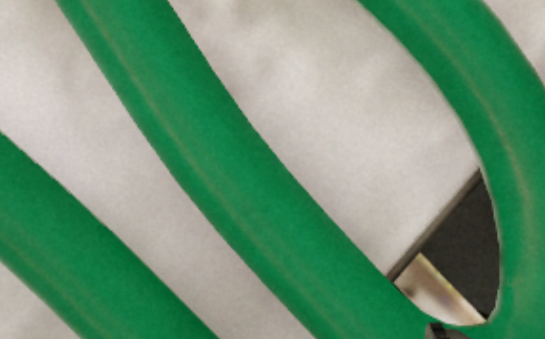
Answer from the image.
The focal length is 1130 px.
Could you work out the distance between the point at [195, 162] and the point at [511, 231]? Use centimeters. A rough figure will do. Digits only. 4
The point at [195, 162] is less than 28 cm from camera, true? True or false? true
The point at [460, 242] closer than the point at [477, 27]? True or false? false
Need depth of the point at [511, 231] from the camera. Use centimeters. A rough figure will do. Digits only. 14
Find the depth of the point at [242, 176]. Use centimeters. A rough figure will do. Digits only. 14
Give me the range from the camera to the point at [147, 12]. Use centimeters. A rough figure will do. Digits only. 13
